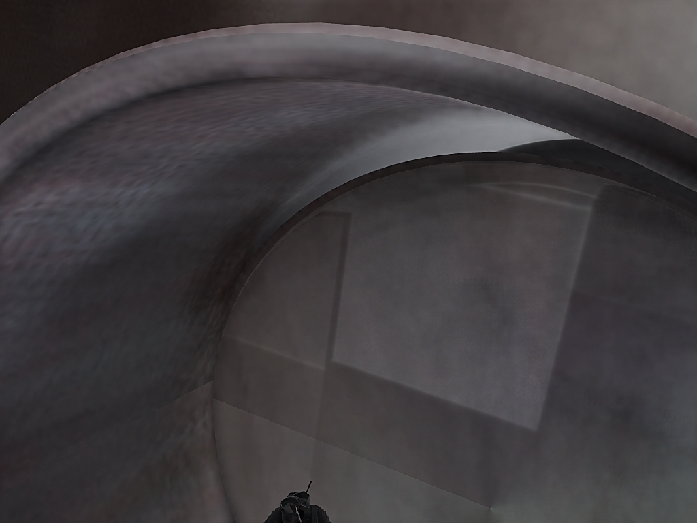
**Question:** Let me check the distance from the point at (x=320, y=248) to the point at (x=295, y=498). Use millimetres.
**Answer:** 196

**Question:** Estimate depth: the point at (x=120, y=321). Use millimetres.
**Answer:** 242

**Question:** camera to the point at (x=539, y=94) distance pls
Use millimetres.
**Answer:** 91

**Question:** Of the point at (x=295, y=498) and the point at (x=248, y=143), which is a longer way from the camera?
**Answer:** point at (x=248, y=143)

